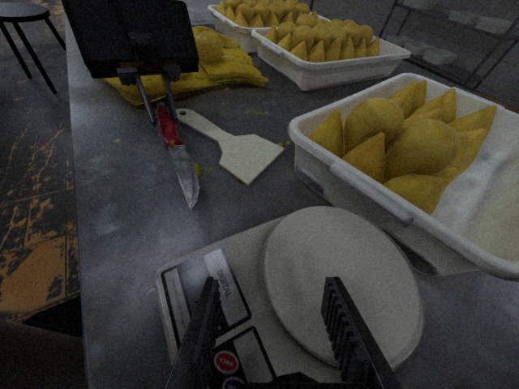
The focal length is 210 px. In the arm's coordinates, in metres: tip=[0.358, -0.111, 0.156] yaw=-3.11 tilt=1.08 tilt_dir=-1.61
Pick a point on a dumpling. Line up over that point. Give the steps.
Dumpling: at (437, 143)
Going straight down, the gripper lands at: (258, 320)
Offset right in the picture ≈ 0.169 m
Offset up in the picture ≈ 0.141 m
Picture right, in the arm's axes = (cos(yaw), sin(yaw)) = (cos(-3.11), sin(-3.11)) = (-1.000, -0.032)
Picture up, in the arm's axes = (-sin(yaw), cos(yaw)) = (0.032, -1.000)
Move = offset right × picture right + offset up × picture up = 0.169 × (-1.000, -0.032) + 0.141 × (0.032, -1.000) = (-0.164, -0.146) m
Goal = tip + move = (0.358, -0.111) + (-0.164, -0.146) = (0.194, -0.257) m
Length of the move = √((-0.164)² + (-0.146)²) = 0.220 m
Lined up already (within 0.02 m)? 0.220 ≥ 0.02, so no
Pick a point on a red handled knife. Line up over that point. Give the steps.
Red handled knife: at (172, 143)
Going straight down, the gripper lands at: (258, 320)
Offset right in the picture ≈ -0.112 m
Offset up in the picture ≈ 0.197 m
Picture right, in the arm's axes = (cos(yaw), sin(yaw)) = (cos(-3.11), sin(-3.11)) = (-1.000, -0.032)
Picture up, in the arm's axes = (-sin(yaw), cos(yaw)) = (0.032, -1.000)
Move = offset right × picture right + offset up × picture up = -0.112 × (-1.000, -0.032) + 0.197 × (0.032, -1.000) = (0.118, -0.193) m
Goal = tip + move = (0.358, -0.111) + (0.118, -0.193) = (0.476, -0.304) m
Length of the move = √(0.118² + (-0.193)²) = 0.226 m
Lined up already (within 0.02 m)? 0.226 ≥ 0.02, so no
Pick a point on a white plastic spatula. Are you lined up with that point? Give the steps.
White plastic spatula: at (249, 156)
Going straight down, the gripper lands at: (258, 320)
Offset right in the picture ≈ -0.010 m
Offset up in the picture ≈ 0.234 m
Picture right, in the arm's axes = (cos(yaw), sin(yaw)) = (cos(-3.11), sin(-3.11)) = (-1.000, -0.032)
Picture up, in the arm's axes = (-sin(yaw), cos(yaw)) = (0.032, -1.000)
Move = offset right × picture right + offset up × picture up = -0.010 × (-1.000, -0.032) + 0.234 × (0.032, -1.000) = (0.017, -0.234) m
Goal = tip + move = (0.358, -0.111) + (0.017, -0.234) = (0.375, -0.345) m
Length of the move = √(0.017² + (-0.234)²) = 0.235 m
Lined up (within 0.02 m)? 0.235 ≥ 0.02, so no
